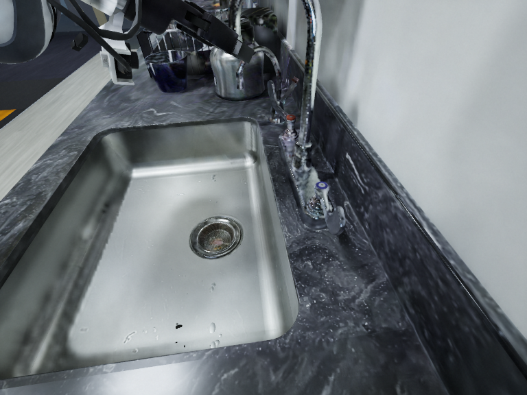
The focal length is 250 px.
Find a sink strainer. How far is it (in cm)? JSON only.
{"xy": [213, 241], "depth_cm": 56.8}
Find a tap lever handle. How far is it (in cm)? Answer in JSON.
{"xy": [338, 227], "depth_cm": 25.5}
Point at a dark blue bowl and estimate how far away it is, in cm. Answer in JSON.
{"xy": [172, 64], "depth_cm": 70.7}
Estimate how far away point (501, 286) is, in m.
0.186
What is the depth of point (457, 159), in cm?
21.3
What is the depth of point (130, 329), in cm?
41.1
